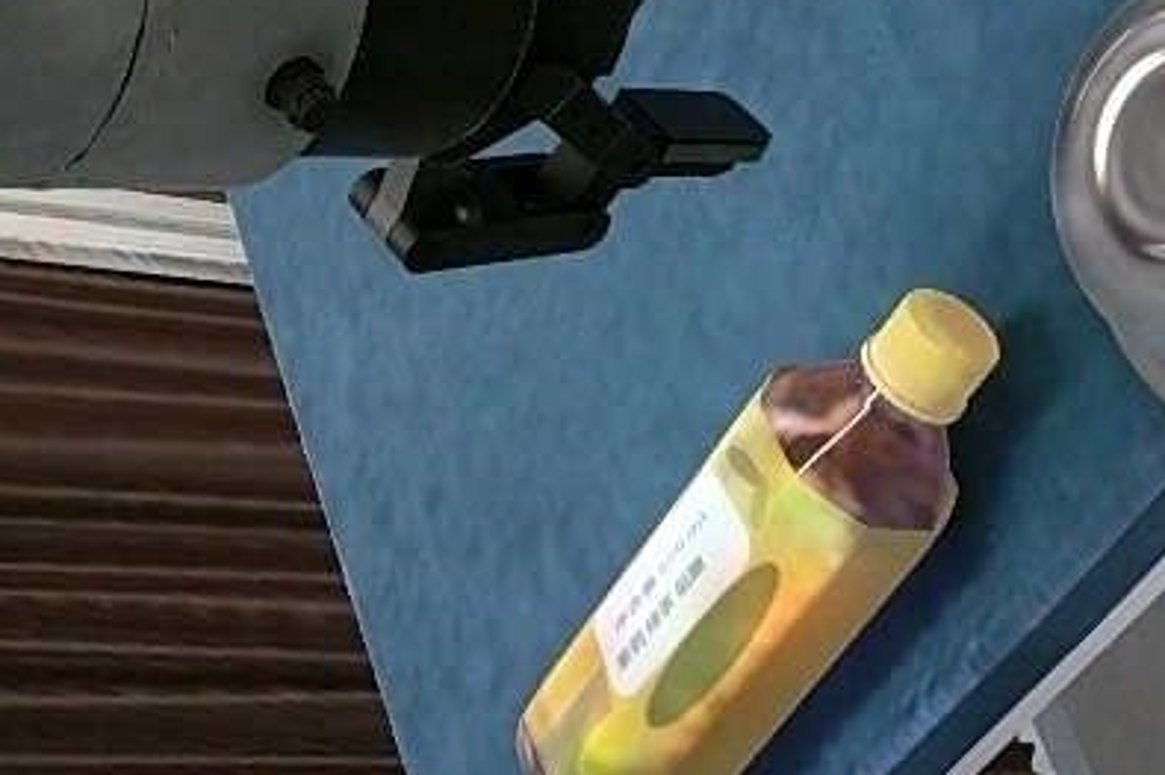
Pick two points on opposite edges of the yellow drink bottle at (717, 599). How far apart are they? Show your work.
Real span ≈ 6.3 cm
Endpoints: (644, 545), (820, 677)
Apparent span = √((820 − 644)² + (677 − 545)²) = 220 px
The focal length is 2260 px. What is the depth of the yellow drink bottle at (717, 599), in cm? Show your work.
Depth = focal length × real span / apparent span = 2260 × 6.3 / 220 = 64.7 cm
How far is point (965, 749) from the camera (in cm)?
66.1
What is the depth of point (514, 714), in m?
0.806
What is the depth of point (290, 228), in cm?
100.3
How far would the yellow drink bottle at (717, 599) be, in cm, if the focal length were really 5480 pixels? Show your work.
Depth = focal length × real span / apparent span = 5480 × 6.3 / 220 = 156.9 cm
